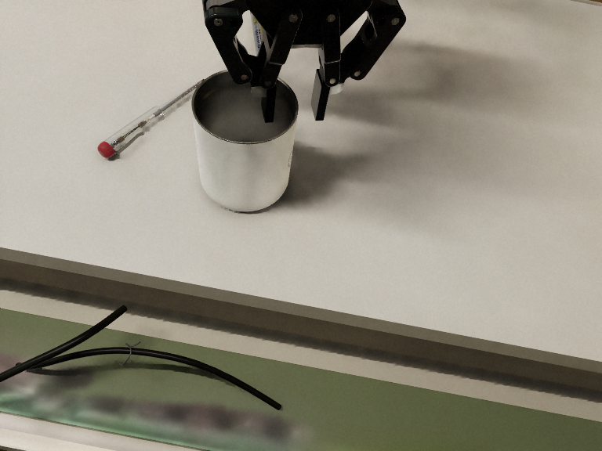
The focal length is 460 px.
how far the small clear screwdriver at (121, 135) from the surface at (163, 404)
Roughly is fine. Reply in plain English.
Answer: The actual distance between the small clear screwdriver at (121, 135) and the surface at (163, 404) is close to 26 centimeters.
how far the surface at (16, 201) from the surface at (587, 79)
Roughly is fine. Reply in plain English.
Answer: The actual distance between the surface at (16, 201) and the surface at (587, 79) is close to 66 centimeters.
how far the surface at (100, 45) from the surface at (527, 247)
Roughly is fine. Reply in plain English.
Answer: The actual distance between the surface at (100, 45) and the surface at (527, 247) is close to 50 centimeters.
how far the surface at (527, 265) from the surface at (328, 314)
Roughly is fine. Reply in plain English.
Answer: The actual distance between the surface at (527, 265) and the surface at (328, 314) is close to 19 centimeters.
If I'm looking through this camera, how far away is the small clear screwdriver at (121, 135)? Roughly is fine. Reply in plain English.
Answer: The image puts the small clear screwdriver at (121, 135) at a depth of 44 centimeters.
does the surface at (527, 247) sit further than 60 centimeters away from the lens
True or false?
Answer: False.
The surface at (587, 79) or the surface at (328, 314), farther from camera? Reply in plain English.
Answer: Of the surface at (587, 79) and the surface at (328, 314), the one with the larger depth is the surface at (587, 79).
